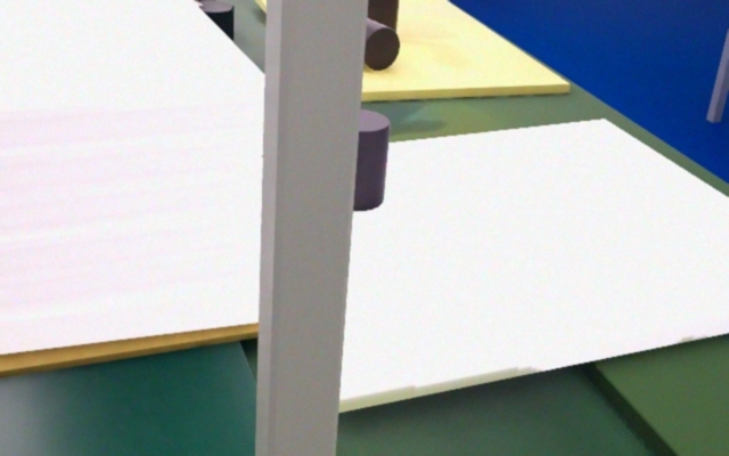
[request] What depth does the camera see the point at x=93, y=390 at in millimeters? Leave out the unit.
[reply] 845
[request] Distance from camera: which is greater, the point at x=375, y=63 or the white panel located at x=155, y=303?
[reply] point at x=375, y=63
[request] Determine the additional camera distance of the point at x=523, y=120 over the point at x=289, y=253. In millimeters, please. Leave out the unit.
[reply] 1076
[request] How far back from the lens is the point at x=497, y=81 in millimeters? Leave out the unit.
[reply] 1620
